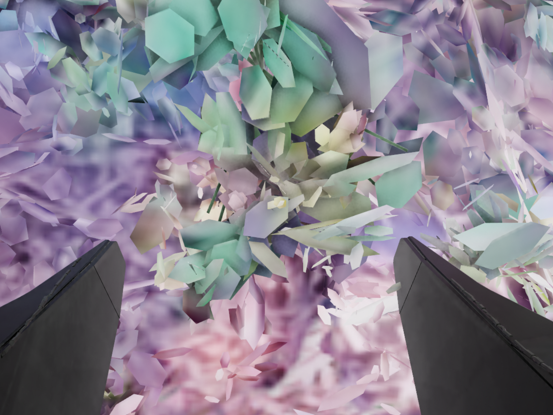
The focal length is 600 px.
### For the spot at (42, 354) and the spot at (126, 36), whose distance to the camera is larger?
the spot at (126, 36)

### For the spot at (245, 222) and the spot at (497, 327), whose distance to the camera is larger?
the spot at (245, 222)

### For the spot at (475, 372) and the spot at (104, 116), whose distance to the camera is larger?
the spot at (104, 116)

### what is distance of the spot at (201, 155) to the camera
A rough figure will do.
~24 cm

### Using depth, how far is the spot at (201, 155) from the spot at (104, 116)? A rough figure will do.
~5 cm

